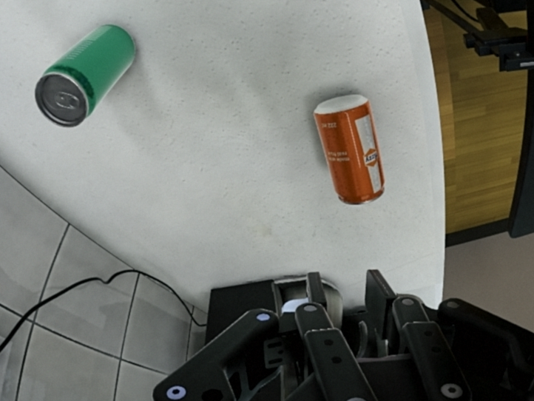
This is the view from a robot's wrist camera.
- closest to claw, the black power cord or the green soda can at column 88, row 64: The green soda can
- axial distance tip to the orange can at column 360, row 148: 5.6 inches
- sideways move to the orange can at column 360, row 148: Right 1.5 inches
- lateral move to align with the point at column 345, row 15: Right 0.9 inches
- the point at column 369, row 58 relative to gripper: Right 2.0 inches, up 6.5 inches, forward 6.0 inches
